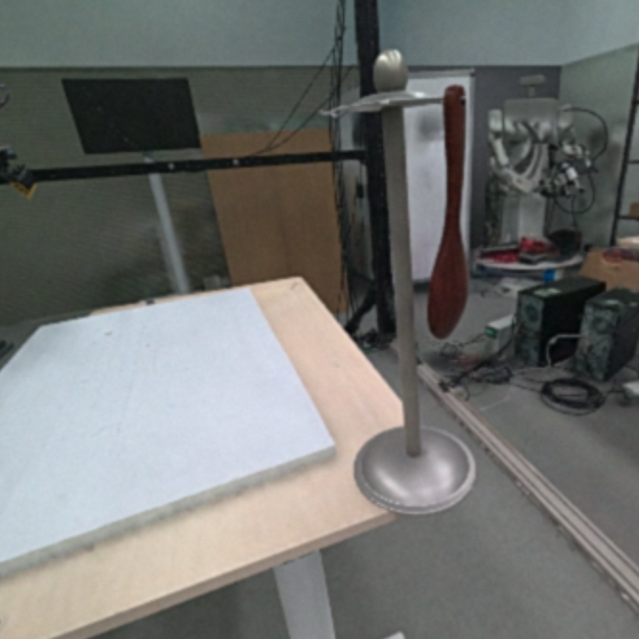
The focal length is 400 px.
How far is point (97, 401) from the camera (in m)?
0.646
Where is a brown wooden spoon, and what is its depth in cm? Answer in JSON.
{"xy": [449, 295], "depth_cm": 35.2}
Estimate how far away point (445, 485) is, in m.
0.448
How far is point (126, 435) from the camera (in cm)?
55.6
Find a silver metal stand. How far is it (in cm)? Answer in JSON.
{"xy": [437, 476], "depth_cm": 45.6}
